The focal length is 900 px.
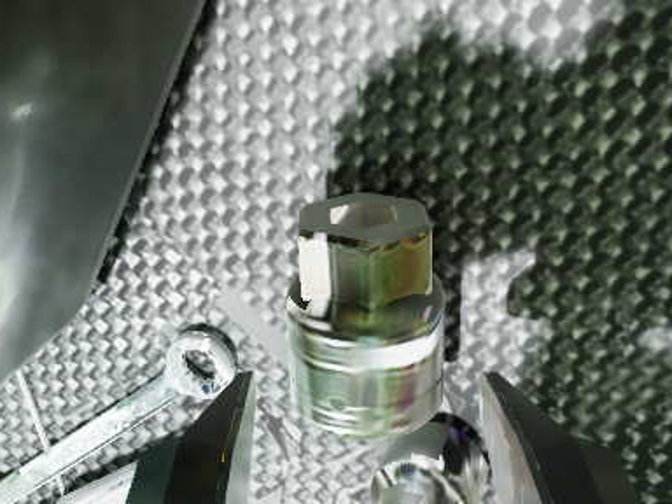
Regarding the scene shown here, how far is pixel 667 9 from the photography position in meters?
0.146

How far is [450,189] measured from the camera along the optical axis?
0.171 metres

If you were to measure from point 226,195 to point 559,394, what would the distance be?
80 millimetres

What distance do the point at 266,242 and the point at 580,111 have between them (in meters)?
0.070

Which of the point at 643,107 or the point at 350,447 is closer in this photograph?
the point at 643,107

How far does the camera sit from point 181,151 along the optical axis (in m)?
0.189

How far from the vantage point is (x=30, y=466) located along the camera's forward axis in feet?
0.776

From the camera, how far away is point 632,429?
0.177 meters

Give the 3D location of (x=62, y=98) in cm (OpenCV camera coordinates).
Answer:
(-4.0, -2.2, 12.9)

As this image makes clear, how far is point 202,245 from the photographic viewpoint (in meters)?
0.197

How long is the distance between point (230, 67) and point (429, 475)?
3.55 inches

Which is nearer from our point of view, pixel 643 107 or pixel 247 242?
pixel 643 107

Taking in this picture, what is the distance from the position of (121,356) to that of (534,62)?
0.398ft

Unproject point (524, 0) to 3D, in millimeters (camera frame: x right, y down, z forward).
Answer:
(32, -43, 153)

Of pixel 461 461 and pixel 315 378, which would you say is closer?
pixel 315 378

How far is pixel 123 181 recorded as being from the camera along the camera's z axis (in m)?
0.176

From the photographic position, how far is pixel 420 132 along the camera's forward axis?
0.169m

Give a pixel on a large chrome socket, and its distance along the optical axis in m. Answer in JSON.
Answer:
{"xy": [349, 244], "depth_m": 0.152}

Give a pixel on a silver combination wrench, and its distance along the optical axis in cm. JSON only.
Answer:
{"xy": [34, 478], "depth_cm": 23.8}
